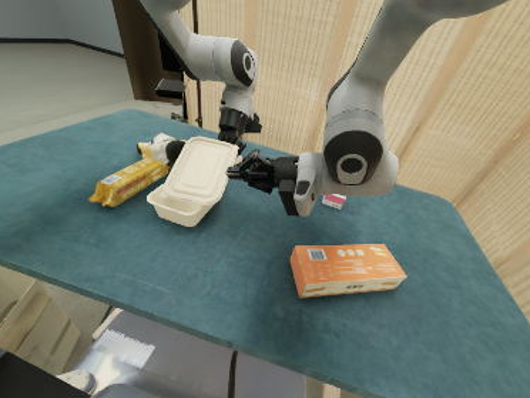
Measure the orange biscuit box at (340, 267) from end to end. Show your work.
Physical span ≈ 23.1 cm
Edge pixels: (293, 272), (397, 263)
Span in the image = √((397 - 293)² + (272 - 263)²) = 104 px
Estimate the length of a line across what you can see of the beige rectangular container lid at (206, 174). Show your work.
Physical span ≈ 13.0 cm
Edge pixels: (175, 163), (227, 181)
Span in the image = √((227 - 175)² + (181 - 163)²) = 55 px
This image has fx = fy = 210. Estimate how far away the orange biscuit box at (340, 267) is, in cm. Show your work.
Depth = focal length · physical span / span in the image = 210 · 23.1 / 104 = 46.6 cm
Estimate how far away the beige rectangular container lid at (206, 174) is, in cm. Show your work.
Depth = focal length · physical span / span in the image = 210 · 13.0 / 55 = 49.6 cm
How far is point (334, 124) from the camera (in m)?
0.326
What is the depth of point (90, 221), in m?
0.461
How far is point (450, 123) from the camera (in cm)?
101.2
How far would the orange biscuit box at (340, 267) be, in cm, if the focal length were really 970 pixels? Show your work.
Depth = focal length · physical span / span in the image = 970 · 23.1 / 104 = 215.5 cm
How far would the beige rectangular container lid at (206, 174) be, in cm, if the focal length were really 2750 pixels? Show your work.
Depth = focal length · physical span / span in the image = 2750 · 13.0 / 55 = 650.0 cm
